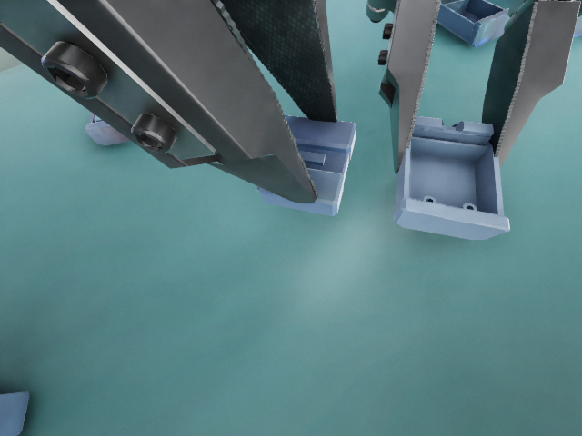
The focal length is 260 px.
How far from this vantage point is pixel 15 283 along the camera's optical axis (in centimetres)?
11.0

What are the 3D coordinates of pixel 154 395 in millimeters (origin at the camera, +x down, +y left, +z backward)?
(60, 46, -88)

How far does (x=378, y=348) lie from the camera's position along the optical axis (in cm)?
9.1

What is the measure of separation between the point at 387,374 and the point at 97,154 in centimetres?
17.3

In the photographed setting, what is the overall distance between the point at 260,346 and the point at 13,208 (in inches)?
5.55

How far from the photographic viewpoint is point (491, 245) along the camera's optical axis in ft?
0.35

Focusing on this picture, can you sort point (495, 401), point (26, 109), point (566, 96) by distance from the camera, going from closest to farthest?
point (495, 401), point (566, 96), point (26, 109)

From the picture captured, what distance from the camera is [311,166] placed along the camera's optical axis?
0.08m

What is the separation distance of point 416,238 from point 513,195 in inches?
2.00

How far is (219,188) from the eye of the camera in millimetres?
129

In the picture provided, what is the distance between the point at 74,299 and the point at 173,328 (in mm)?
45

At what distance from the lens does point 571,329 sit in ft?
0.30

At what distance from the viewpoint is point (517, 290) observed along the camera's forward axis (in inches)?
3.85

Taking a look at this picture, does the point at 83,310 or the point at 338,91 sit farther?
the point at 338,91

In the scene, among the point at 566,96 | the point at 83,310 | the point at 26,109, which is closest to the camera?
the point at 83,310

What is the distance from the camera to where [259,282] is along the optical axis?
0.343ft

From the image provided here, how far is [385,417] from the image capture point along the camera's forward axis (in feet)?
0.27

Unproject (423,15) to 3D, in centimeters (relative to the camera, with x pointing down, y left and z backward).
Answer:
(-6.9, -4.5, -8.9)

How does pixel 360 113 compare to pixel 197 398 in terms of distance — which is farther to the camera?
pixel 360 113

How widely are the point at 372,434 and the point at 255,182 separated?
3.29 inches

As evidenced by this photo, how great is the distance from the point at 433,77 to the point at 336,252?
131mm

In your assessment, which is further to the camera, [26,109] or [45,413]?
[26,109]

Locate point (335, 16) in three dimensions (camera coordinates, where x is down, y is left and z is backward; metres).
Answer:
(-0.155, -0.034, -0.202)
